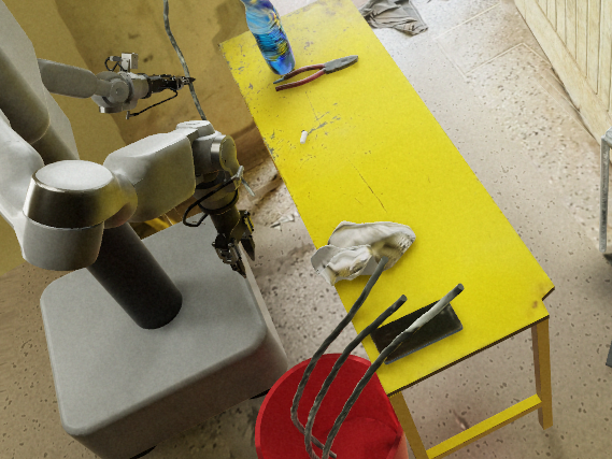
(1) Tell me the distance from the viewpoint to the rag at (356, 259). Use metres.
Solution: 1.49
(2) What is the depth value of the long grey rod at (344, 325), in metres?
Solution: 1.47
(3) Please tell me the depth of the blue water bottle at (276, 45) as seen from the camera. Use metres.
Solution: 1.86
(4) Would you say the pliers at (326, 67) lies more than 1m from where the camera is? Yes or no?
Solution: yes
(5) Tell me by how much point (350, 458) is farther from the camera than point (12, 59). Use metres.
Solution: 0.60
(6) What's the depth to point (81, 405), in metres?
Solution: 1.88
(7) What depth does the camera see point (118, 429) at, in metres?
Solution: 1.88
